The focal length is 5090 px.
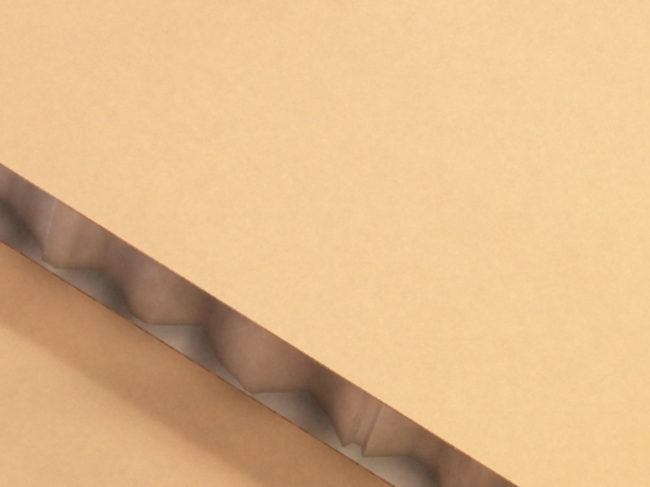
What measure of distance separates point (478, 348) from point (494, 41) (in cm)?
3.6

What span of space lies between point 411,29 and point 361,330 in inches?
1.43

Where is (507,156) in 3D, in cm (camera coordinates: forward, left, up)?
(57.3, -2.1, 1.0)

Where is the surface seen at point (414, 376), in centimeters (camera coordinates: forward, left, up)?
(56.4, -1.0, -1.5)

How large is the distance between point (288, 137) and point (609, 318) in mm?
41

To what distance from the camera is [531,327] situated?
567mm

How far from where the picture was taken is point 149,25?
1.879 feet

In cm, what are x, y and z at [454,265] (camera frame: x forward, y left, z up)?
(56.8, -1.4, -0.2)

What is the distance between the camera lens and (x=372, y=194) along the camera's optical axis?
1.869 ft

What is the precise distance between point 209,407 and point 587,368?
47 millimetres

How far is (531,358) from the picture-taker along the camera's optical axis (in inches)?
22.29

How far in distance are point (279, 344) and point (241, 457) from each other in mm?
20

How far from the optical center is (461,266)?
22.38 inches

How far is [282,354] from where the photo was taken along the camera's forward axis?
0.57 m

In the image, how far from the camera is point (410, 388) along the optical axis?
56.3 centimetres

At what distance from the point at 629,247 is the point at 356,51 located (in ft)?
0.12

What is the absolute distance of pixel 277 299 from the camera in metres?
0.56

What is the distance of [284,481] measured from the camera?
0.58 meters
